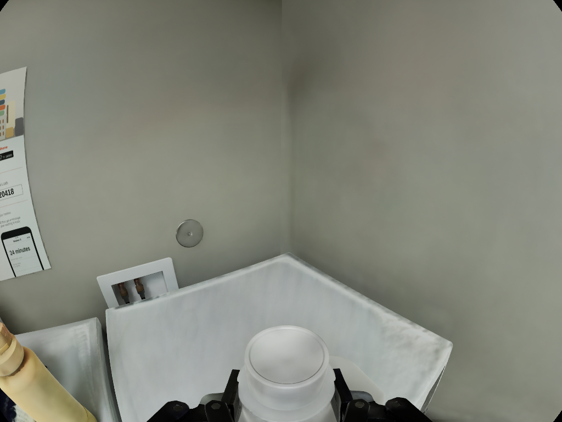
How far is the spot at (122, 170) from me, looking through this camera? (Unit: inches) Return JSON. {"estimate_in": 23.4}
farther from camera: the spot at (440, 307) or the spot at (539, 248)? Return JSON. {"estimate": "spot at (440, 307)"}
The spot at (185, 35) is how far from the camera? (Unit: inches) Return JSON. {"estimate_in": 23.0}
Assess if the spot at (261, 246) is at a larger distance from the camera than the spot at (387, 142). Return JSON. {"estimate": true}
is the spot at (465, 307) further away than 10 inches from cam
Return JSON. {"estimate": true}
What's the distance between the spot at (539, 248) and the spot at (387, 142)? (Unit: inches) Return JSON. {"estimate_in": 19.7}
